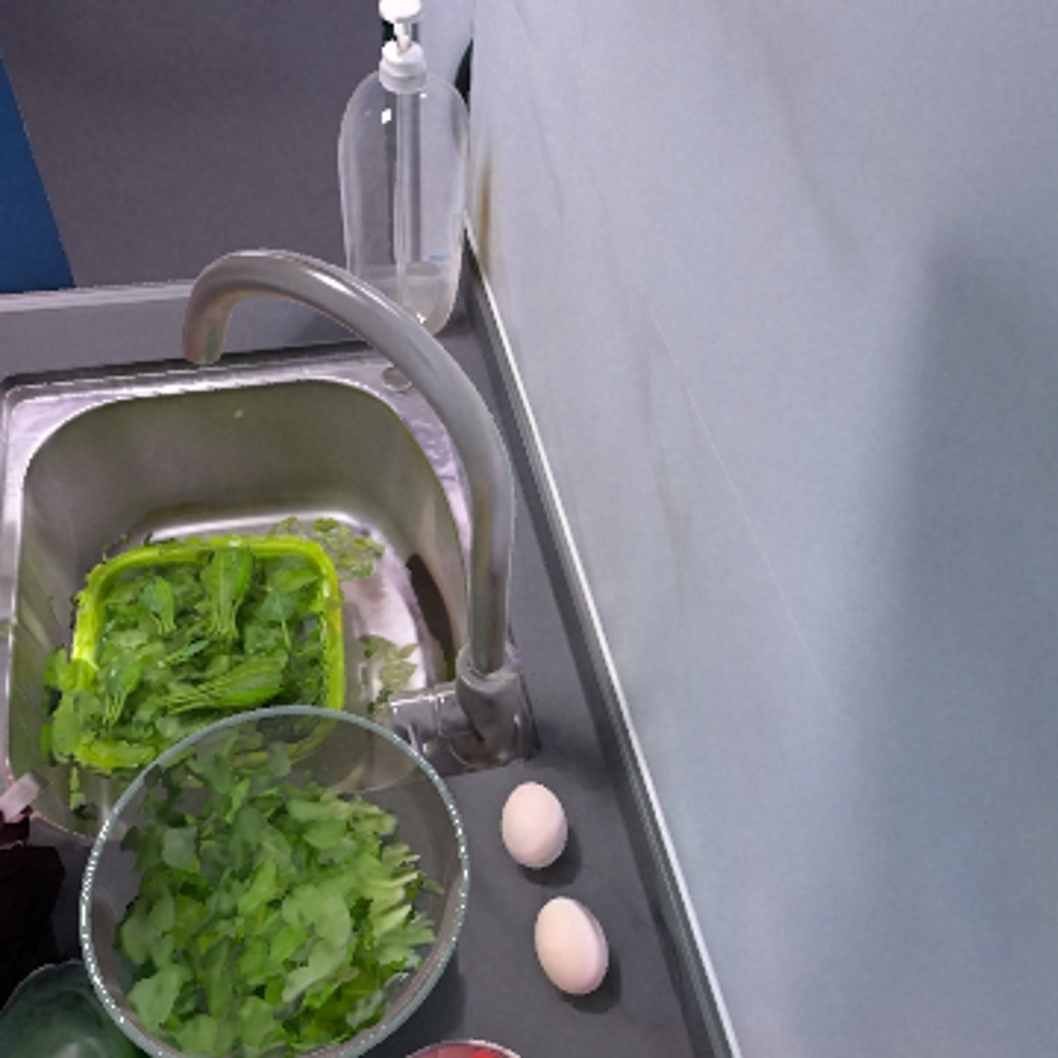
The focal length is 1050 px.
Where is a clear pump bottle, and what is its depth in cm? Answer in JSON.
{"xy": [398, 163], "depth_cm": 83.7}
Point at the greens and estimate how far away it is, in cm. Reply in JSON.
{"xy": [245, 971], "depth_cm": 55.2}
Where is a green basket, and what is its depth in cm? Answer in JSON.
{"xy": [80, 671], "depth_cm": 88.1}
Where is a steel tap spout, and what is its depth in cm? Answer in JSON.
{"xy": [477, 736], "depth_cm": 73.0}
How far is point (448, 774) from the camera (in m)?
0.759
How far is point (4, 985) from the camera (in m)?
0.610
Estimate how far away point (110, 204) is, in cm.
175.5
